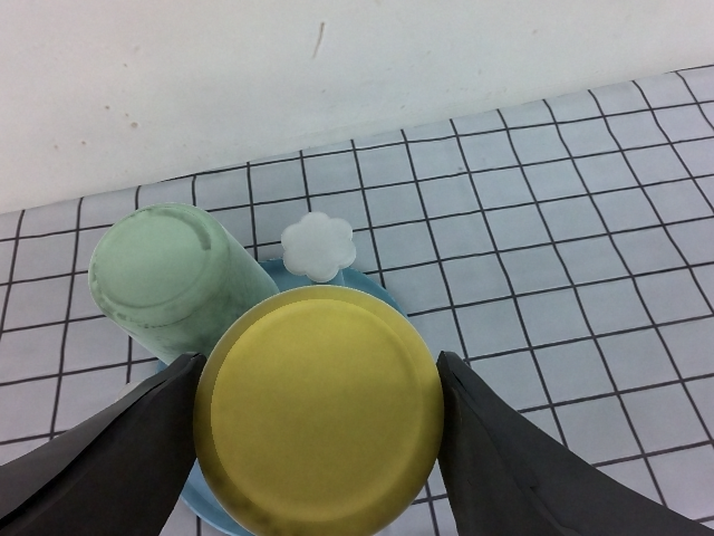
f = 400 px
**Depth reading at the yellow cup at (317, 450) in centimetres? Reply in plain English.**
The yellow cup at (317, 450) lies at roughly 8.4 cm from the camera.

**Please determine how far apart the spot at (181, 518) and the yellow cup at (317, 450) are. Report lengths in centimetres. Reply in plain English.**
The actual distance between the spot at (181, 518) and the yellow cup at (317, 450) is close to 21.8 cm.

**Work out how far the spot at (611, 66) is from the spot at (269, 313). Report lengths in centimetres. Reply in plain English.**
The direct distance between the spot at (611, 66) and the spot at (269, 313) works out to 42.3 cm.

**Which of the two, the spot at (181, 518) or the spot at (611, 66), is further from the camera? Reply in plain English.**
Of the spot at (181, 518) and the spot at (611, 66), the more remote from the camera is the spot at (611, 66).

